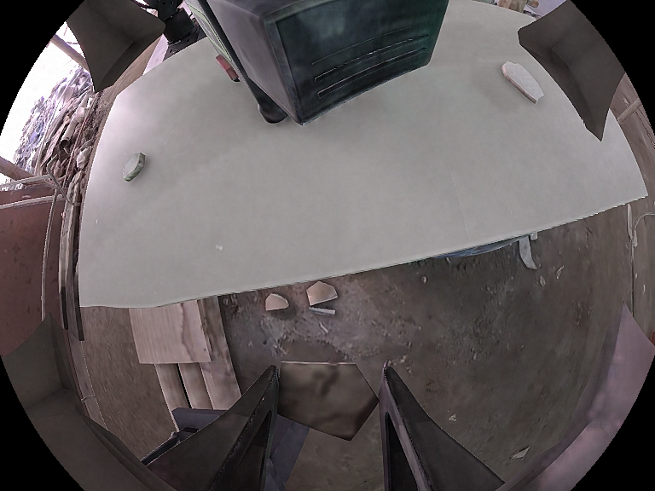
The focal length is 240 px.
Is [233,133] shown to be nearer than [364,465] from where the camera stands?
Yes

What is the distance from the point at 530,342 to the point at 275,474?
1.929 feet

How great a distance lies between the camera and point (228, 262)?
11.8cm

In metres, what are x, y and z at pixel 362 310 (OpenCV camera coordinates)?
(0.070, 0.132, 0.466)

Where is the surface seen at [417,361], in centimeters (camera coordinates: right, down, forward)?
(18.7, 24.2, 43.0)

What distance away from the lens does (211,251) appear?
0.121m

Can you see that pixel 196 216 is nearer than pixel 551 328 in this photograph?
Yes

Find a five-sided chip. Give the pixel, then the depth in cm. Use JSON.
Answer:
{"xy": [334, 400], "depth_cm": 8.5}

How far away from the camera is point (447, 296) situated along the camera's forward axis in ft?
1.463

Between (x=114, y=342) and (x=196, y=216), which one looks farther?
(x=114, y=342)

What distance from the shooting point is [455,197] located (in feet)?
0.352

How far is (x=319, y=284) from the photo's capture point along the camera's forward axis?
477 mm

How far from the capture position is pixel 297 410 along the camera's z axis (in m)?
0.083

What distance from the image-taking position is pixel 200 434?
4.4 centimetres

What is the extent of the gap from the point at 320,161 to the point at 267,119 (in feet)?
0.144

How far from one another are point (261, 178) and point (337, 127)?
51 millimetres

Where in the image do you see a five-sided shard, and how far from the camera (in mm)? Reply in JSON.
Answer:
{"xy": [315, 293], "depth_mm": 475}

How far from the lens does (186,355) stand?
40.9 centimetres

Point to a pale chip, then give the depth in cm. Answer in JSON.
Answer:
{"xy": [130, 172], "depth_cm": 13.7}

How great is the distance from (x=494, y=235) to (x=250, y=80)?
0.474ft
